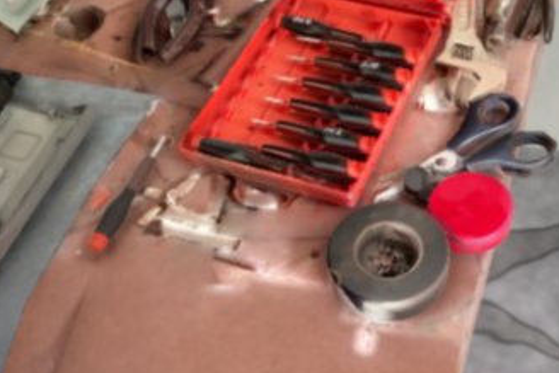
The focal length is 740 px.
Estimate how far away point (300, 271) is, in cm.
48.8
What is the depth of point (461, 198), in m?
0.494
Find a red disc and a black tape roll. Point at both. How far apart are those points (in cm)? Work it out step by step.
Red disc: at (479, 196), depth ≈ 49.3 cm
Black tape roll: at (394, 218), depth ≈ 47.9 cm
Offset in the image plane ≈ 5.9 cm
Depth offset = 49.3 − 47.9 = 1.4 cm
Straight-line distance = √(offset in the image plane² + depth offset²) = √(5.9² + 1.4²) = 6.1 cm
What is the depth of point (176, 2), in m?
0.624
